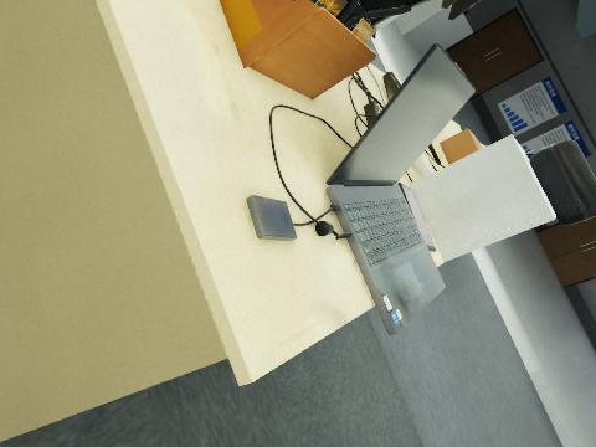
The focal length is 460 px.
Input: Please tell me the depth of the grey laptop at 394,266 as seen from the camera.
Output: 0.769 meters.
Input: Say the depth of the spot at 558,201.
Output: 1.202 meters.
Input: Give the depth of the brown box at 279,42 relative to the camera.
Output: 0.636 meters.
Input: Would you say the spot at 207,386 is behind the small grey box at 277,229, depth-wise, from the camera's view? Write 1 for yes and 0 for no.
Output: 1
